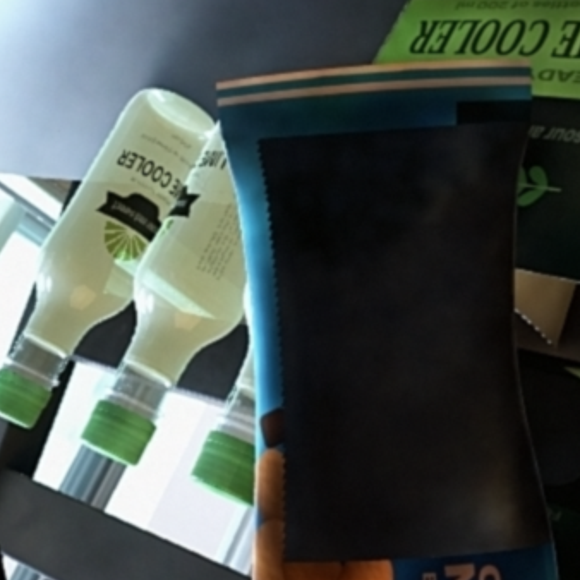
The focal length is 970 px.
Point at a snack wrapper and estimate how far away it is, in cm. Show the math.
Location: (412, 357)
Edges: (255, 391), (519, 377)
Apparent size = sqrt((519 - 255)^2 + (391 - 377)^2) = 264 px
Physical size ≈ 3.9 cm
Depth = focal length * physical size / apparent size = 970 * 3.9 / 264 = 14.3 cm
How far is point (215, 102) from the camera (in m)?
0.469
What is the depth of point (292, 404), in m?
0.143
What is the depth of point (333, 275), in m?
0.147
